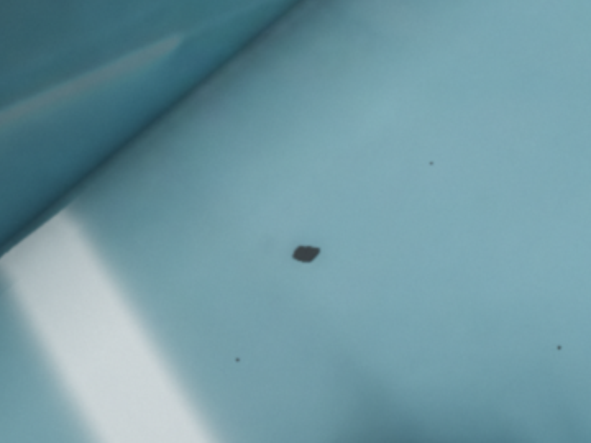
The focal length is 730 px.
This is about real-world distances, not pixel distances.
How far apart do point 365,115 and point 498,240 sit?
0.05 metres

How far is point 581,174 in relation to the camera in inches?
8.26

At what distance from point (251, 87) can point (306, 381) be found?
8.8 centimetres

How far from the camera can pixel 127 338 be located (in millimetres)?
214

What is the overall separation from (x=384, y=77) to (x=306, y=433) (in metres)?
0.11

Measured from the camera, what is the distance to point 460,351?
20.4 centimetres

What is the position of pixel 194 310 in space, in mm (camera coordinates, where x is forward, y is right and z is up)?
(214, -28, -25)

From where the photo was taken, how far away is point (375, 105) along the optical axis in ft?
0.72

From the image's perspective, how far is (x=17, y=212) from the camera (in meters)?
0.21

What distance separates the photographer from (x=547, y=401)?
20.0 centimetres

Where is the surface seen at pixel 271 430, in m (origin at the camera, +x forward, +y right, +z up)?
(0.206, -0.006, -0.057)

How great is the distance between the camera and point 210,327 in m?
0.21

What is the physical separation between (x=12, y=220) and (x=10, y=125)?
4.1 cm

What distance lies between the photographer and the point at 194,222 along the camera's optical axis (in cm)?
21.8

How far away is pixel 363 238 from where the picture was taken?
213mm

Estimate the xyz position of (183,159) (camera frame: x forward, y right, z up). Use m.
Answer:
(0.222, -0.033, 0.019)
